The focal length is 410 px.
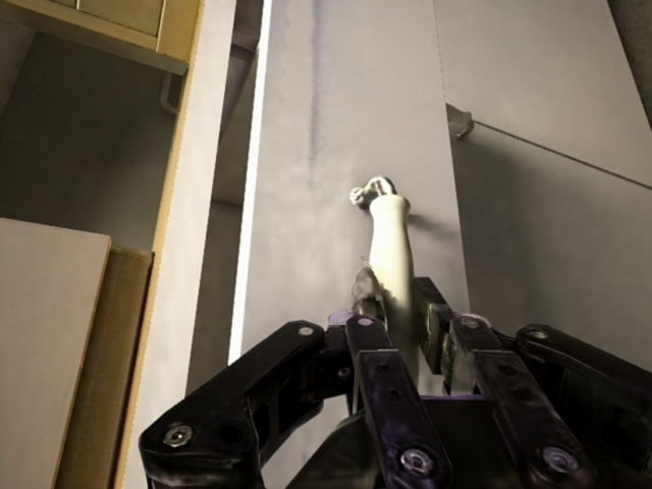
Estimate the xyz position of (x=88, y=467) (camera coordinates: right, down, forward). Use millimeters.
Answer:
(-214, 201, 369)

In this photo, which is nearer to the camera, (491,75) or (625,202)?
(491,75)

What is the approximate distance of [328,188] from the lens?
8.20 inches

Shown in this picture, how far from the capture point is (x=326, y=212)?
203mm

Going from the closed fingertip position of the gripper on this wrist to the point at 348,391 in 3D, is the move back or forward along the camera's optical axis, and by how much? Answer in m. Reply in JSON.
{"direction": "back", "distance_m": 0.048}

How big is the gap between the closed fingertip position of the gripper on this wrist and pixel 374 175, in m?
0.081

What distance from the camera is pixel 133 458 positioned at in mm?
235

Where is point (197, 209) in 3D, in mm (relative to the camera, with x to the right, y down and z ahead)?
(-95, -26, 301)

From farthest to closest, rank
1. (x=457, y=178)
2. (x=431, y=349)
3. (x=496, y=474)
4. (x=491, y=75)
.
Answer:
(x=491, y=75)
(x=457, y=178)
(x=431, y=349)
(x=496, y=474)

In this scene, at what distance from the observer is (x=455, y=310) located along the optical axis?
0.714ft

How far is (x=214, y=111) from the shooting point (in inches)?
13.20

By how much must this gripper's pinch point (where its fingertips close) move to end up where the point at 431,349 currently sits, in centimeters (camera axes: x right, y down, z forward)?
(0.9, 1.3, -2.8)

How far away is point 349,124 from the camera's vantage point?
0.230 meters

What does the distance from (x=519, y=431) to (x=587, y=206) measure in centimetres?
60.2

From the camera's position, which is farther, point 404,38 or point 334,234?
point 404,38

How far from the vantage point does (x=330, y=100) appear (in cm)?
23.0

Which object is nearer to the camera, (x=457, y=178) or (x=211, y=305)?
(x=457, y=178)

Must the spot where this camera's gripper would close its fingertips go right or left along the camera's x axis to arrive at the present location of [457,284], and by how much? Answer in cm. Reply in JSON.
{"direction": "right", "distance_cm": 4.4}

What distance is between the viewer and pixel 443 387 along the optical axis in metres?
0.135

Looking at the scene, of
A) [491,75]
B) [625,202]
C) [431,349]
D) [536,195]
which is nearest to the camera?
[431,349]

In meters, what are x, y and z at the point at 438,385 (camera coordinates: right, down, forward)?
(0.054, 0.068, 0.197)

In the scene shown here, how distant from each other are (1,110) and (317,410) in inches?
58.74

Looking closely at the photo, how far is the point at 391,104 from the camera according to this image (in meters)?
0.251

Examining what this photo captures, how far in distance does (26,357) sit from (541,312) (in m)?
0.514

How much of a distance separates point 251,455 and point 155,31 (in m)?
0.538

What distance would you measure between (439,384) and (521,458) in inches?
5.05

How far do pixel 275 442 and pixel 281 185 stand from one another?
0.119m
